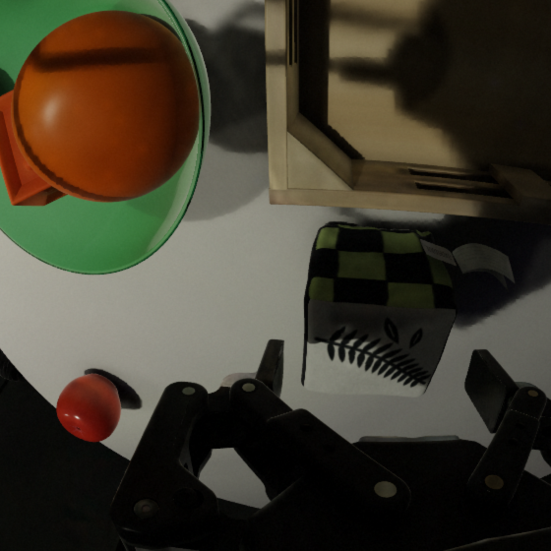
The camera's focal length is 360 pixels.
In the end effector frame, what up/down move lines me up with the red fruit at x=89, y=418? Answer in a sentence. To bring the jaws onto the red fruit at x=89, y=418 vertically in the wrist view, the gripper should travel 15.2 cm down.
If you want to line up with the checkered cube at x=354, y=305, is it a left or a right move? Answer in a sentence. Aligning the TCP with the checkered cube at x=354, y=305 requires a shift to the left.
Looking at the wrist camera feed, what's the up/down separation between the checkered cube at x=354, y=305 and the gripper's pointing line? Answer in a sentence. In the wrist view, the vertical jog that puts the tool tip in line with the checkered cube at x=354, y=305 is 2.1 cm up.
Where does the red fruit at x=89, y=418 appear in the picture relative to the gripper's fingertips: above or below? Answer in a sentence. The red fruit at x=89, y=418 appears below the gripper's fingertips in the picture.
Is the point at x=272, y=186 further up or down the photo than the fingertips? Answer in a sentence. In the photo, the point at x=272, y=186 appears further up.
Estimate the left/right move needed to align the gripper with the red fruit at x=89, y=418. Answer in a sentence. The lateral offset of the red fruit at x=89, y=418 from the gripper fingertips is 26.4 cm to the left.
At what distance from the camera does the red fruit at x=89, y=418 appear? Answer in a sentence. From the viewpoint of this photo, the red fruit at x=89, y=418 is 31.3 cm away.
